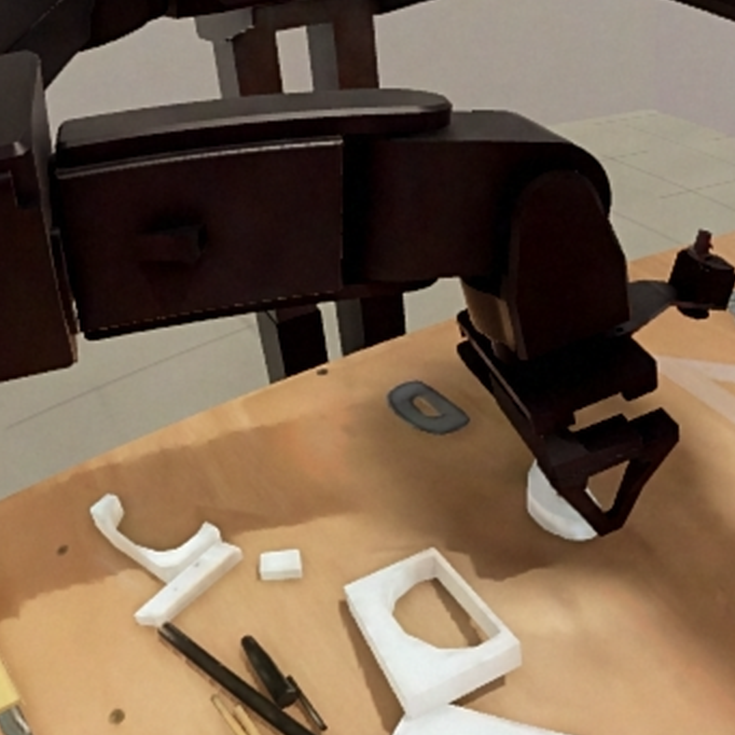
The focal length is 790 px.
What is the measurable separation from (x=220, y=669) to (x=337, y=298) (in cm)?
18.6

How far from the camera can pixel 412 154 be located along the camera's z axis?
0.287 meters

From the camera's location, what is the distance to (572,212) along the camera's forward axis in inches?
12.00

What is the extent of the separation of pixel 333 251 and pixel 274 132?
50 mm

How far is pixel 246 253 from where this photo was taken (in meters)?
0.286

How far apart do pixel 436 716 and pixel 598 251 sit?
210 millimetres

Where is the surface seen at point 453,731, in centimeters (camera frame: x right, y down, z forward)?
(3.6, 15.4, 30.9)

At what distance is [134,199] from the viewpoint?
10.32 inches

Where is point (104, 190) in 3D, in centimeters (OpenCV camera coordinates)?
(-8.8, -6.2, 25.7)

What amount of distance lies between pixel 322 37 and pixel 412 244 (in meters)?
0.497

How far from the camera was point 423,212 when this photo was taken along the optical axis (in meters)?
0.300

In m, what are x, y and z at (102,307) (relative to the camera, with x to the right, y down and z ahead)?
(-0.095, -0.024, 0.277)

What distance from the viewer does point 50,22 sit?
400 millimetres

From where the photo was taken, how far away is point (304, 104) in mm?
287

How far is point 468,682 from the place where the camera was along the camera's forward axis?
32.2 centimetres

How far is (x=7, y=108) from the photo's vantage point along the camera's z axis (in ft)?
0.759
